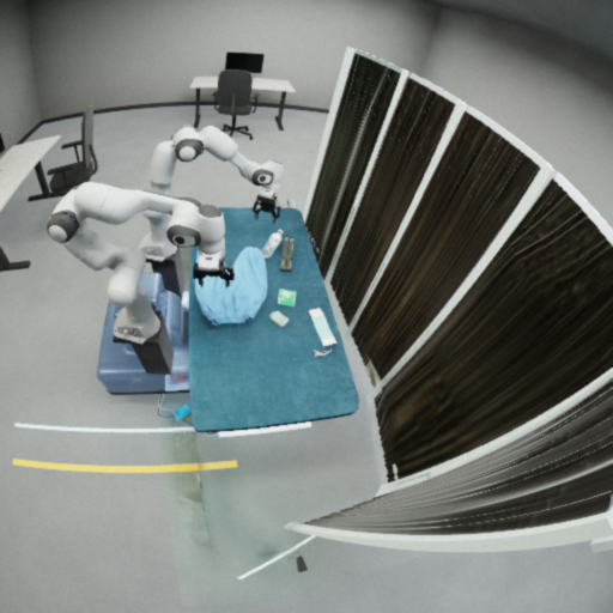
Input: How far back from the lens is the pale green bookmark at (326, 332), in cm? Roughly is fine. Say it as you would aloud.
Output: One hundred forty-eight centimetres.
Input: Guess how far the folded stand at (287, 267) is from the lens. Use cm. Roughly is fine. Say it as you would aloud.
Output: One hundred sixty-seven centimetres.
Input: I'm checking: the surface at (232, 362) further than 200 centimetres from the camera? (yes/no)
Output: No.
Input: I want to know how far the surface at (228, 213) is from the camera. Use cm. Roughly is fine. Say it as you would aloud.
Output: One hundred eighty-nine centimetres.
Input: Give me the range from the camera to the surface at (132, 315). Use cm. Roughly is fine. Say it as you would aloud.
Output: One hundred fourteen centimetres.
